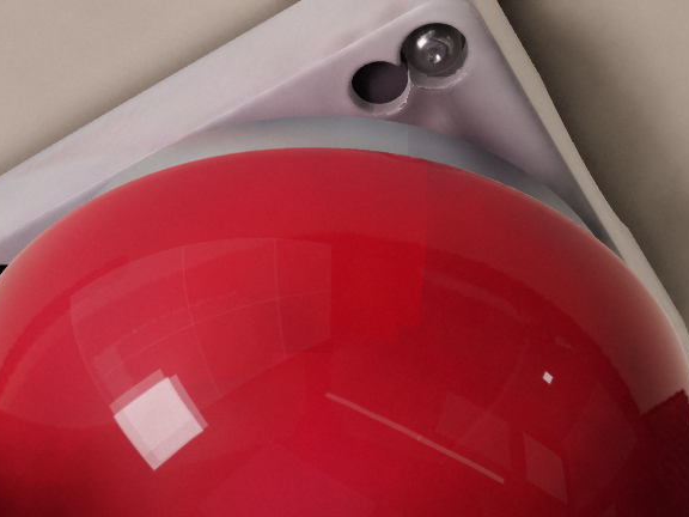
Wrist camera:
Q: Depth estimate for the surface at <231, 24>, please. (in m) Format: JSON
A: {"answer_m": 0.144}
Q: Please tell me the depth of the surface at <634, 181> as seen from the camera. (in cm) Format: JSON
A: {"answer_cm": 15.9}
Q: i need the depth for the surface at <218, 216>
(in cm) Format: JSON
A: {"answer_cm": 10.4}
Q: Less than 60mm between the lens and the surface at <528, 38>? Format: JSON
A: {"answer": false}
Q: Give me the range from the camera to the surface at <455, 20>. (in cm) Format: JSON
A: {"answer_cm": 12.0}
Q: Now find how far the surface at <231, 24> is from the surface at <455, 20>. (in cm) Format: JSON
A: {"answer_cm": 3.7}
